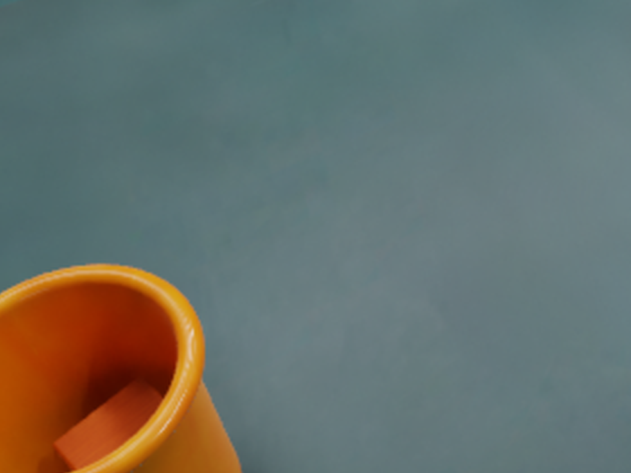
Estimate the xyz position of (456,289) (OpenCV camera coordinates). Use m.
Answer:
(0.040, 0.015, 0.296)

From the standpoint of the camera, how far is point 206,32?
0.406 m

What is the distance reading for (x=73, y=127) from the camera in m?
0.382

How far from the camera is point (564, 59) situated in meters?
0.356

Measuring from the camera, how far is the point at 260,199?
13.29 inches

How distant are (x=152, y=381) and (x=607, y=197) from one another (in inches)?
5.68

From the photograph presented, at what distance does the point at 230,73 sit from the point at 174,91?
2.1 centimetres

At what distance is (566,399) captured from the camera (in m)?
0.263

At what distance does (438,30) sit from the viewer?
380 millimetres

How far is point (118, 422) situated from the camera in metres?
0.246

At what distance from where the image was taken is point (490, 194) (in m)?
0.319

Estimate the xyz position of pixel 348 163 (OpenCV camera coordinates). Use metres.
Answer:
(0.011, -0.024, 0.341)

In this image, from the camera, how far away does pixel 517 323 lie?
283 mm

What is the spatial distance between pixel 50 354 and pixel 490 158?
0.495 ft

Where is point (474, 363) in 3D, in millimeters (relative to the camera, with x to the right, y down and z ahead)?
(43, 34, 277)
